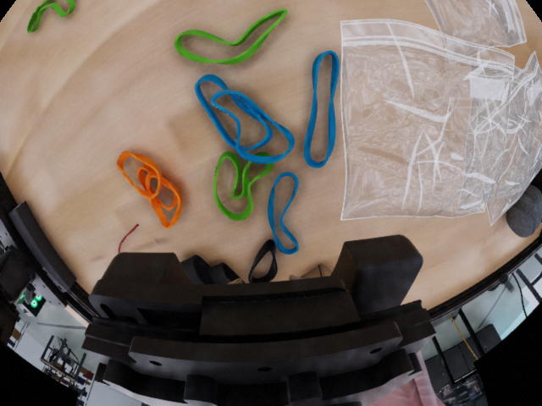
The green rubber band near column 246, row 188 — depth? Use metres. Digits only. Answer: 0.163
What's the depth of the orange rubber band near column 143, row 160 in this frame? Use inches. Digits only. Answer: 5.8
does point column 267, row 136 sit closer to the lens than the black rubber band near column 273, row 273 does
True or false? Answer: true
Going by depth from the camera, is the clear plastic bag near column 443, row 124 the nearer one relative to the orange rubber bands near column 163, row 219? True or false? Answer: true
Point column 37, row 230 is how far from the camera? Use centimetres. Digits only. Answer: 18.3
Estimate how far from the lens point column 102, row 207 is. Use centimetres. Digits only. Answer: 17.7
